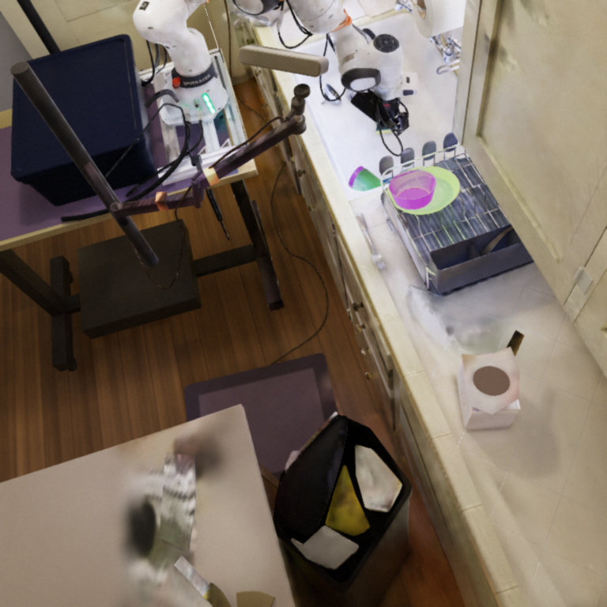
From the camera, the surface at [156, 270] is more distant than the waste bin at pixel [353, 492] by 3 feet.
The range from the camera to the surface at [145, 348] is 8 feet.
In this image, the depth of the white box at pixel [491, 377] is roughly 4 feet.
As the crow flies, the surface at [47, 14] to the cutlery holder at pixel [510, 254] is 8 feet.
